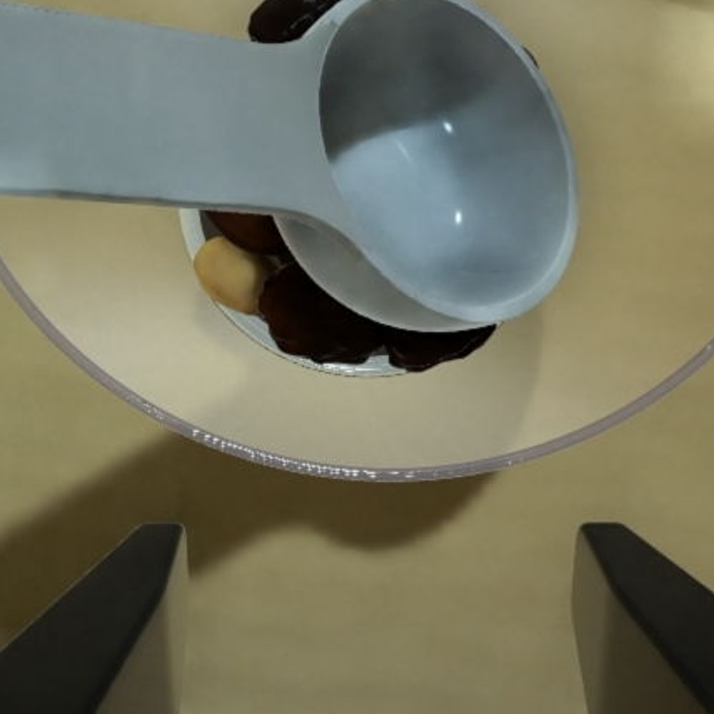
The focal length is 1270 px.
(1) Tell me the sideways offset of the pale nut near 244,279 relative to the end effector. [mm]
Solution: 17 mm left
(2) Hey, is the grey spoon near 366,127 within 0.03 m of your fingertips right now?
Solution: no
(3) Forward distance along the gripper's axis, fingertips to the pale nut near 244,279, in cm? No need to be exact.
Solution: 6 cm
